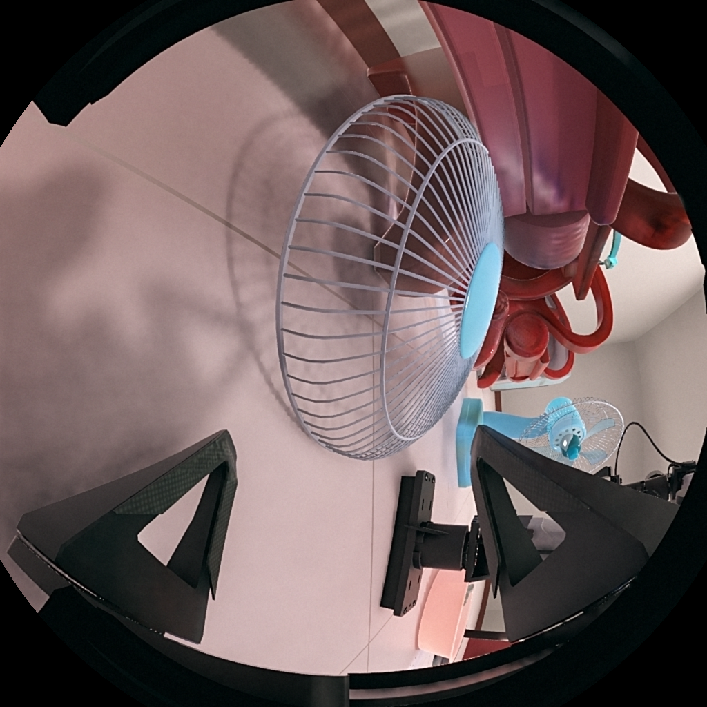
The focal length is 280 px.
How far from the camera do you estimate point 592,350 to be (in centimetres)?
65.2

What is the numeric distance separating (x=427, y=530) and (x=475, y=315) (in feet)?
0.823

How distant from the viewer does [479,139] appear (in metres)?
0.167

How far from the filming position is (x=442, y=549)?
0.261 metres

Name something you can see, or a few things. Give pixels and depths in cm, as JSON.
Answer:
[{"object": "wire fan guard", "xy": [475, 326], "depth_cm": 21.4}, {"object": "small blue electric fan", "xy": [568, 424], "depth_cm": 56.3}]

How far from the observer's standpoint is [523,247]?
11.21 inches

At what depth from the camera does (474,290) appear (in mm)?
188

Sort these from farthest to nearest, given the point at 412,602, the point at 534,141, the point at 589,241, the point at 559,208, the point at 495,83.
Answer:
the point at 589,241 → the point at 412,602 → the point at 559,208 → the point at 534,141 → the point at 495,83

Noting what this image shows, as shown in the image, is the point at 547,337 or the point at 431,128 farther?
the point at 547,337

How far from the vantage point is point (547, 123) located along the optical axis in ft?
0.426

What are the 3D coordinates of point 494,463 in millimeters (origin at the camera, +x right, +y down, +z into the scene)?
(45, 35, 77)

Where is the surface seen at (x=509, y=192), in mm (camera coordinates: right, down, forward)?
(156, -161, 219)

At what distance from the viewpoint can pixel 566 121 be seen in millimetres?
120

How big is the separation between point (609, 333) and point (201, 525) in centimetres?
96.0

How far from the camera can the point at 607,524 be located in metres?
0.030

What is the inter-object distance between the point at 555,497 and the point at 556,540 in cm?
29.7

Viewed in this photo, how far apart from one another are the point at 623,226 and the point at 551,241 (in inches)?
5.69

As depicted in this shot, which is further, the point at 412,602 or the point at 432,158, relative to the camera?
the point at 432,158
